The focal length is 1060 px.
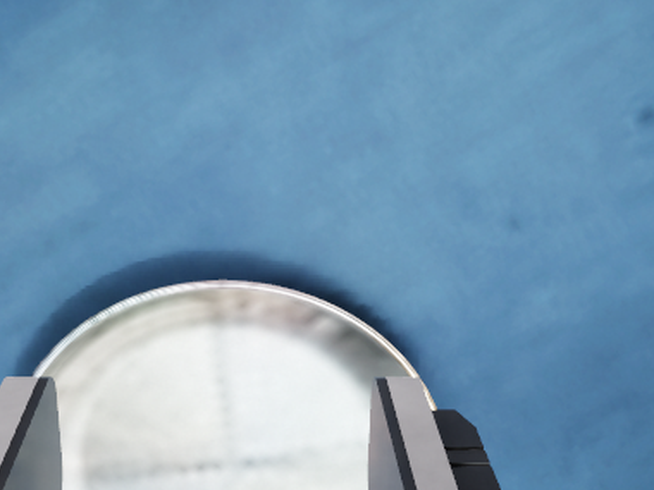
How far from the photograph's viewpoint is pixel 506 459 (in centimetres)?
34.7

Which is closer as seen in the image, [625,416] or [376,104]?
[376,104]

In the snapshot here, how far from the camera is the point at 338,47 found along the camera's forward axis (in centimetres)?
29.6

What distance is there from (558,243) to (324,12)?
0.10 m

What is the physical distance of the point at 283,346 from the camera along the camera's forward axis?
1.069ft

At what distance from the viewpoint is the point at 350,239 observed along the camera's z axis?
31.7cm

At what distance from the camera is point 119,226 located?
312 mm

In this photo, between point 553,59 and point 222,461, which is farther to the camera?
point 222,461

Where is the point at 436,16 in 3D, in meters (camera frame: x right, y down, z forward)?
(0.029, -0.062, 0.295)

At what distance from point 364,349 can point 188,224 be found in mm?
65

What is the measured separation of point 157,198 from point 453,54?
0.307 ft

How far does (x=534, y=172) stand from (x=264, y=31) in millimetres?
88

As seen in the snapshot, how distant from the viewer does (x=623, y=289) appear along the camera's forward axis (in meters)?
0.33

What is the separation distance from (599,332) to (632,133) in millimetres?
63

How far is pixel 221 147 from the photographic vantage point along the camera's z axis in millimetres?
305

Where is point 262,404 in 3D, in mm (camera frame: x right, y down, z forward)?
(-20, 51, 333)

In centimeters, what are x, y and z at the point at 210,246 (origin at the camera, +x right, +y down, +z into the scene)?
(-3.5, 0.0, 31.5)

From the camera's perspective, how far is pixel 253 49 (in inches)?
11.62

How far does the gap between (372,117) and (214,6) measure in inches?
2.13

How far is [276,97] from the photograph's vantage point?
0.30 m

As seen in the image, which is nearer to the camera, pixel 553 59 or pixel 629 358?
pixel 553 59
